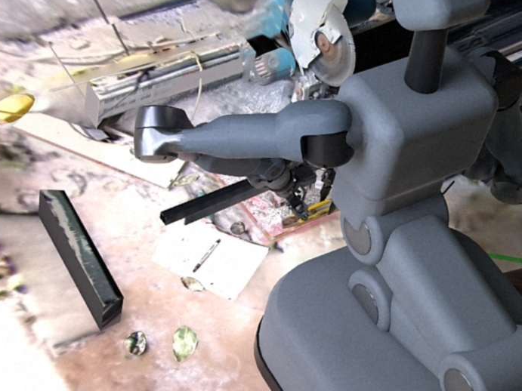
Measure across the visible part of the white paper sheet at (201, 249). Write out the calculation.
Actual size ~ 24.5 cm
Opposite edges: (166, 231), (252, 276)
Size in the image = sqrt((252 - 166)**2 + (276 - 231)**2) = 97 px
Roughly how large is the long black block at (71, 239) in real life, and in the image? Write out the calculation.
Actual size ~ 38.2 cm
Opposite edges: (44, 189), (117, 323)
Size in the image = sqrt((117 - 44)**2 + (323 - 189)**2) = 153 px
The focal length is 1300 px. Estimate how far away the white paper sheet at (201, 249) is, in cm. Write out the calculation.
Depth = focal length * actual size / size in the image = 1300 * 24.5 / 97 = 328.4 cm
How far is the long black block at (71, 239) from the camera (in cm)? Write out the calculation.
Depth = focal length * actual size / size in the image = 1300 * 38.2 / 153 = 324.6 cm
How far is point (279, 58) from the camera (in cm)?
343.7
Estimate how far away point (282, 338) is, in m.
2.831
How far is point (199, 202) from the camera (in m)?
3.160
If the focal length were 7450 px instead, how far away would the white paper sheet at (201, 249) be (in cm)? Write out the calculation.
Depth = focal length * actual size / size in the image = 7450 * 24.5 / 97 = 1881.7 cm
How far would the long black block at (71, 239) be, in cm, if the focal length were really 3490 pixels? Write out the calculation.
Depth = focal length * actual size / size in the image = 3490 * 38.2 / 153 = 871.4 cm
